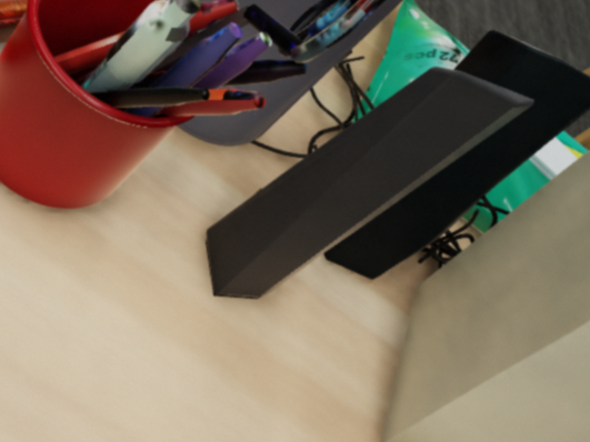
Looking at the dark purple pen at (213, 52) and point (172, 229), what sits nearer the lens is the dark purple pen at (213, 52).
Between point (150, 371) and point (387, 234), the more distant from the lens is point (387, 234).
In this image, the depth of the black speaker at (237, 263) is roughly 43.1 cm.
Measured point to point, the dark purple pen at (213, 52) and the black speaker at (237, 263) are 13.0 cm apart.
